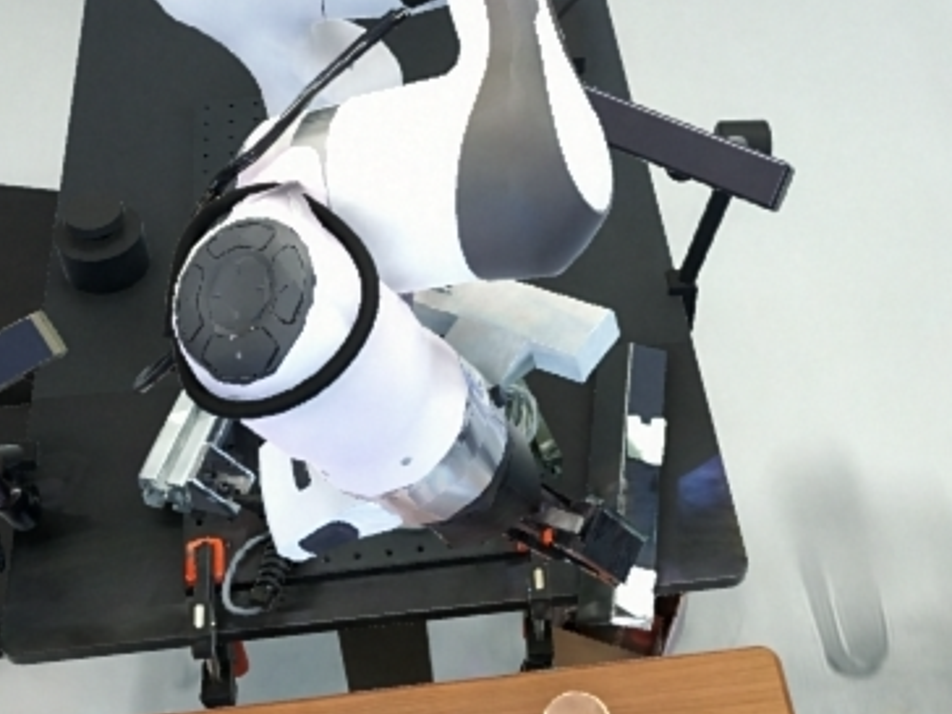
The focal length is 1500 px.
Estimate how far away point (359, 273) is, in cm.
64.2
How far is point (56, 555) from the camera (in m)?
1.227
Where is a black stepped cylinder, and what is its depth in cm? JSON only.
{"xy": [119, 239], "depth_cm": 140.3}
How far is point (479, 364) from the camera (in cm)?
77.5
